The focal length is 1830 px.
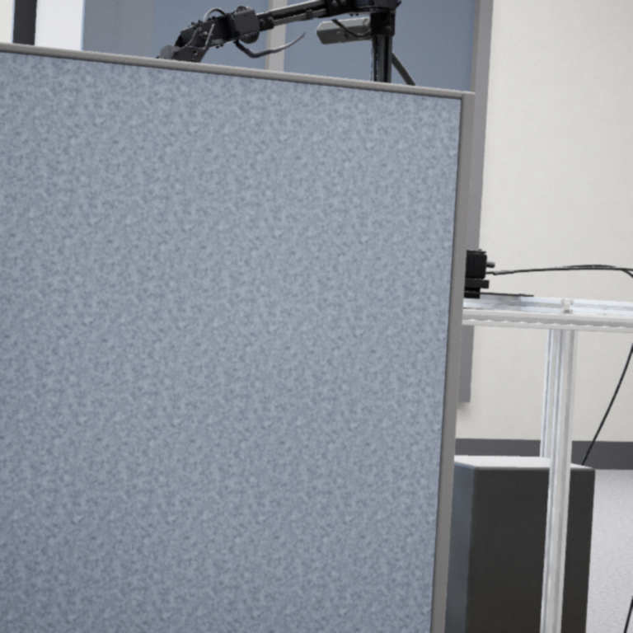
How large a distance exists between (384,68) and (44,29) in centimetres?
44.8

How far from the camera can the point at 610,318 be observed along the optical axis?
2402 millimetres

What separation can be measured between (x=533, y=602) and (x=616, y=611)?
0.894m

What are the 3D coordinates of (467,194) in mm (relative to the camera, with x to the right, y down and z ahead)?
(176, -142, 2131)

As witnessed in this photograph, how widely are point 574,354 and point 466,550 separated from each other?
41.8 cm

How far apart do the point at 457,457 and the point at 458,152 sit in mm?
759

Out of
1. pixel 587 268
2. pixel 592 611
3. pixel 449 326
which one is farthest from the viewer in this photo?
pixel 592 611

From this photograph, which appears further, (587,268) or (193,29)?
(587,268)

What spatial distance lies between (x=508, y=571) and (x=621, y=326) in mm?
458

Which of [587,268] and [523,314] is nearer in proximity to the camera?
[523,314]

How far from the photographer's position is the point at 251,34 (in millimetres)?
2258

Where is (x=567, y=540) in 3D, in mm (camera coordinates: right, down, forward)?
(372, 332, 2711)

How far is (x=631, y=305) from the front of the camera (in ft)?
8.789

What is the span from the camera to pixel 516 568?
2.678 metres

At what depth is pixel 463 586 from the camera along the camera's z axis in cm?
266.3

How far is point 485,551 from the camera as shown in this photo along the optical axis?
265.6cm

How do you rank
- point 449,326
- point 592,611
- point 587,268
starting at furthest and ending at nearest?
1. point 592,611
2. point 587,268
3. point 449,326

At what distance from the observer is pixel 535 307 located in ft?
8.009

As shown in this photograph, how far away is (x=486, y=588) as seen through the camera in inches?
104.69

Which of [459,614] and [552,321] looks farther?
[459,614]

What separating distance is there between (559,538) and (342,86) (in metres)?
0.702

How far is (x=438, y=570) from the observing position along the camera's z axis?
2.136m

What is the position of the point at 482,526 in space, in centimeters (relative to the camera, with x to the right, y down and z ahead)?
(24.1, 30.4, 265.2)
